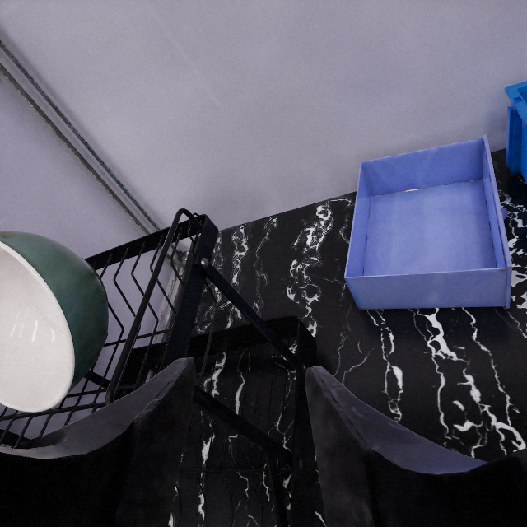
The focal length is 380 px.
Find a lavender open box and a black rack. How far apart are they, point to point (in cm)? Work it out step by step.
Lavender open box: pixel (445, 207), depth ≈ 53.9 cm
Black rack: pixel (186, 346), depth ≈ 25.6 cm
Offset across the image ≈ 34.0 cm
Depth offset = 53.9 - 25.6 = 28.3 cm
Total distance = √(offset across the image² + depth offset²) = √(34.0² + 28.3²) = 44.2 cm
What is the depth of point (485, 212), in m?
0.506
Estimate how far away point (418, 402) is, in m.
0.393
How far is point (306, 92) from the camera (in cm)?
54.4
